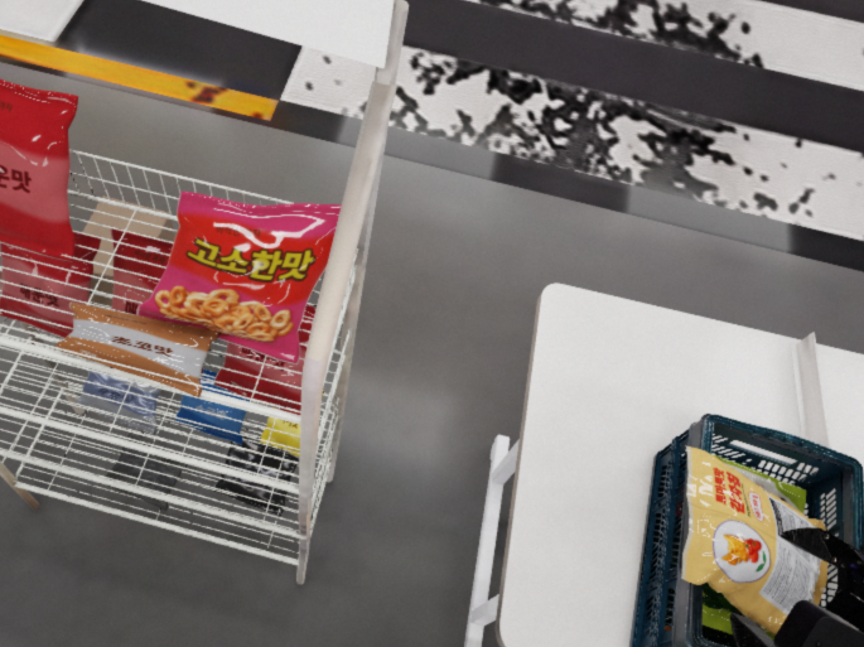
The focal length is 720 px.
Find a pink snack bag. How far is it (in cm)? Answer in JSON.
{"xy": [264, 264], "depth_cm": 85.3}
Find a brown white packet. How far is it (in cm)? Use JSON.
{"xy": [111, 336], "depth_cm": 90.2}
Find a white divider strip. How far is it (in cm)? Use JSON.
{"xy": [805, 401], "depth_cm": 113.1}
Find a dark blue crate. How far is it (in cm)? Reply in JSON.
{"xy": [666, 479], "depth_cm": 102.0}
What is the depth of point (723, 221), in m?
2.287
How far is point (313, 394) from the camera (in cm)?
78.3
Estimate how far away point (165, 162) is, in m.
2.259
